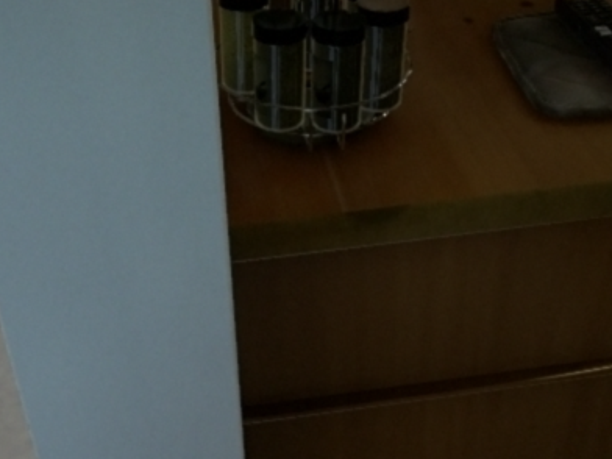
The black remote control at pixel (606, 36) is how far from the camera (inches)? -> about 34 inches
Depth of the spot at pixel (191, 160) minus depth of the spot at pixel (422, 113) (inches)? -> about -13 inches
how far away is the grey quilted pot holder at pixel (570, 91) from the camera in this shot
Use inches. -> about 33 inches
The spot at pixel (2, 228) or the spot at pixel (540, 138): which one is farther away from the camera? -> the spot at pixel (540, 138)
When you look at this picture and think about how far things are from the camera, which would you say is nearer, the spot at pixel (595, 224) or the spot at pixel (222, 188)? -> the spot at pixel (222, 188)
